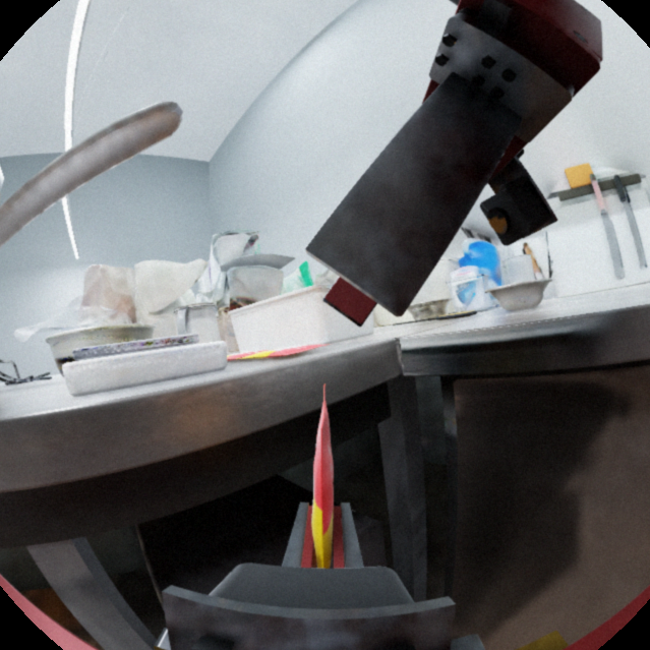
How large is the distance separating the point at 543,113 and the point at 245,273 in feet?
2.275

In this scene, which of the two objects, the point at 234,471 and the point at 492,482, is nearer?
the point at 234,471

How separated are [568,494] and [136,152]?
398mm

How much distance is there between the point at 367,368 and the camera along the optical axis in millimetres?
256

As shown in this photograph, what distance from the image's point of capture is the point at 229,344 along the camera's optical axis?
0.721 meters

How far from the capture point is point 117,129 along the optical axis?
68 millimetres

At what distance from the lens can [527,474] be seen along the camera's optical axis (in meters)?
0.211

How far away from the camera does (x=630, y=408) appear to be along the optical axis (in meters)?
0.138

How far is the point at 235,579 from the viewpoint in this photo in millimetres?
25

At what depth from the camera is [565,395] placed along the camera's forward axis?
0.612ft

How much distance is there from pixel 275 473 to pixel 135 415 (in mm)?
116

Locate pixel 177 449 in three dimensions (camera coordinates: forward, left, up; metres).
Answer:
(0.141, 0.084, -0.071)

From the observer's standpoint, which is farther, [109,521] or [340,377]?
[340,377]

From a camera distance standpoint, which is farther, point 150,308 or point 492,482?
point 150,308

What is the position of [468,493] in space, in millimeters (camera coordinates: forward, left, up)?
(260, -160, -190)

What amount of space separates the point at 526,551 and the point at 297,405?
31.5cm

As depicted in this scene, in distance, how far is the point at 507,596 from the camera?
0.204 m
